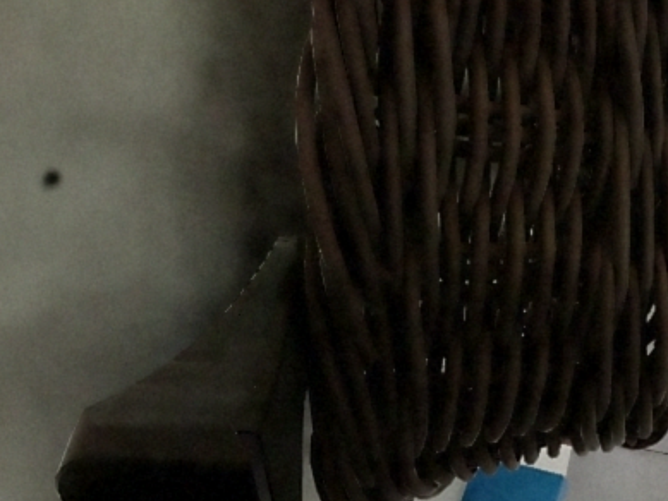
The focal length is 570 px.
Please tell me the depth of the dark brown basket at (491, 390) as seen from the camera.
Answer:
10 centimeters
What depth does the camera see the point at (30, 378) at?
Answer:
8 centimeters
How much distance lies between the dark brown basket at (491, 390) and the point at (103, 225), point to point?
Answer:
7 centimeters
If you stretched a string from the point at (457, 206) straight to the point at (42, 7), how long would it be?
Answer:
7 centimeters
